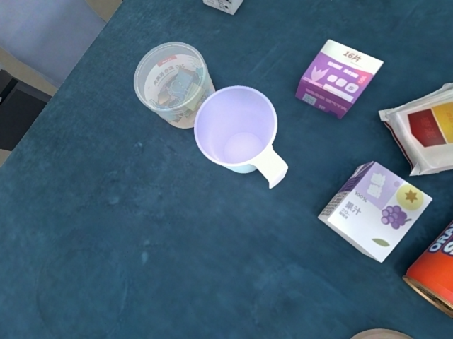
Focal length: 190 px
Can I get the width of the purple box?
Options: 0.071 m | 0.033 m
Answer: 0.071 m
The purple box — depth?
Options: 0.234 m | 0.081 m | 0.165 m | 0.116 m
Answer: 0.234 m
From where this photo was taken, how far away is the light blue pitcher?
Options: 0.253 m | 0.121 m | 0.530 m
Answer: 0.253 m
